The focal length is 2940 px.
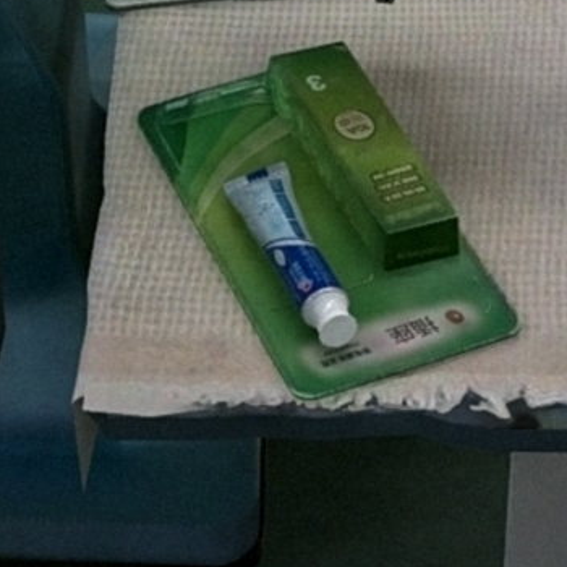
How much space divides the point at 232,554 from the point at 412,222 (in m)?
0.702

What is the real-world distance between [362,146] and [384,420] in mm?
253

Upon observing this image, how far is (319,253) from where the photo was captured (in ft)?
7.366

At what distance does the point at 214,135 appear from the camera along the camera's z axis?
239.3 cm

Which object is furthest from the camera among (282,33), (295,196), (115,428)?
(282,33)

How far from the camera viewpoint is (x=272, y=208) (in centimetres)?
228.1

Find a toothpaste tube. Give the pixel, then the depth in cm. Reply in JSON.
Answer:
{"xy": [306, 279], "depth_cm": 221.7}

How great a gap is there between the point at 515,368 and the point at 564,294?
90mm

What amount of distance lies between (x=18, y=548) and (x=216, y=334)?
708 millimetres

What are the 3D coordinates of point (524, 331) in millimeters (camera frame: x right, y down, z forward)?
(183, 36, 2234)

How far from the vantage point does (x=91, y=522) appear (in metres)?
2.842

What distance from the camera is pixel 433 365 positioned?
2209 millimetres

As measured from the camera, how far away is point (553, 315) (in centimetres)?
224.6

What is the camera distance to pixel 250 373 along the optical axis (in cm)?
220.5

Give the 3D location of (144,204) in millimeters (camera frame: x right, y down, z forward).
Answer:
(-110, -63, 2339)

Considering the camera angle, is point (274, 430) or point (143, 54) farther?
point (143, 54)

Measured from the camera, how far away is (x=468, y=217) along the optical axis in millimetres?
2325
